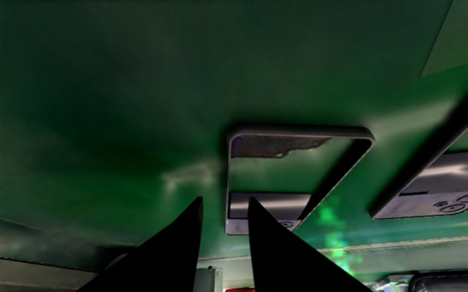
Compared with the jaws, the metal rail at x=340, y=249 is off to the right.
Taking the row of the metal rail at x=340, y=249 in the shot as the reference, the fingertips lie above it.
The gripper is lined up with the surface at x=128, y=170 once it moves 6.6 cm left and 1.1 cm up.
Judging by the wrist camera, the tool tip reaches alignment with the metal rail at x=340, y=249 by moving down.
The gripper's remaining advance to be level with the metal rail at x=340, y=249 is 10.7 cm.
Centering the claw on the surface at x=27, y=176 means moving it 14.1 cm left and 0.5 cm up.
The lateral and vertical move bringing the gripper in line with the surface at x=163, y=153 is 3.7 cm left and 2.8 cm up.
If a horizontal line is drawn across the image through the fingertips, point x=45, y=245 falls below it.
